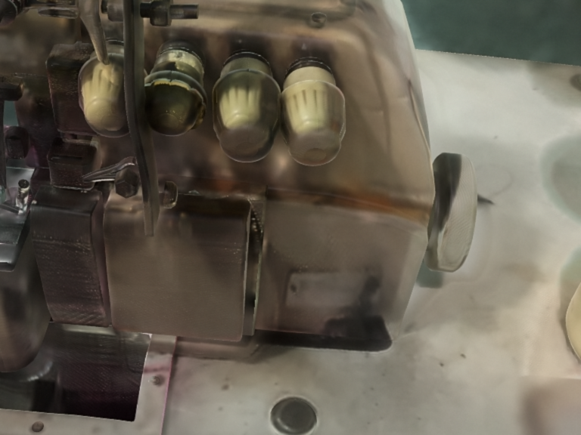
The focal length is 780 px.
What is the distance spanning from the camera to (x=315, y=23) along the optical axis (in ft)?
1.193

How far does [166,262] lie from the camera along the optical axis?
40.4 cm

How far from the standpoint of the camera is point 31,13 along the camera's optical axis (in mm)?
351

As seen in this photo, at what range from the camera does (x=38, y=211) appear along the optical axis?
379 millimetres

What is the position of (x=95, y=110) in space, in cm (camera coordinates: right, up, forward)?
(-8.2, 4.5, 33.0)

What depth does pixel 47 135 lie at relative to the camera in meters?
0.389

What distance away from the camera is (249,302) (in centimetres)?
45.4

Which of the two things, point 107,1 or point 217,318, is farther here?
point 217,318

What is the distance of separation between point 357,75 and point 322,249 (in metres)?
0.105

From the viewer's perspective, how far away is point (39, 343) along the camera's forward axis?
44.9 centimetres

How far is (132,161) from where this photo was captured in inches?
13.83

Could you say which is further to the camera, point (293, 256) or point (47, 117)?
point (293, 256)

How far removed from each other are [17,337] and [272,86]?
7.89 inches

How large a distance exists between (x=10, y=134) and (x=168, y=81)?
0.292 feet

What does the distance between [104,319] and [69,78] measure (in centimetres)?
14.8

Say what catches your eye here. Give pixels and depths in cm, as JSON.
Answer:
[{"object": "tension knob", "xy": [173, 110], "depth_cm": 33.3}]

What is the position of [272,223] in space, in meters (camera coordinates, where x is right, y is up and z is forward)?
(-0.010, -0.003, 0.418)

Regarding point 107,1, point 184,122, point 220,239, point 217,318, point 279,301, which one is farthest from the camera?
point 279,301
